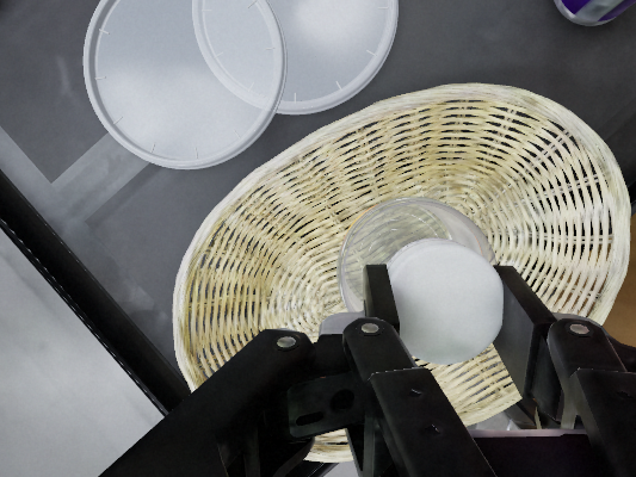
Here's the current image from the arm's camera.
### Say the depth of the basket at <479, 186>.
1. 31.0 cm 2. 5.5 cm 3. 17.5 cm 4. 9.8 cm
1

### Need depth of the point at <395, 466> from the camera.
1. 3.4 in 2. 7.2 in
1

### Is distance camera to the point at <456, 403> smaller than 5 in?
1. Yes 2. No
2

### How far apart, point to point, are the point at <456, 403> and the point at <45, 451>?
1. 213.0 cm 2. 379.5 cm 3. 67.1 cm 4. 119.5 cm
4

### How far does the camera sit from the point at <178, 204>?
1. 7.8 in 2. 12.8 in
2

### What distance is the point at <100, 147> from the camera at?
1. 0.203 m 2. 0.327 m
2

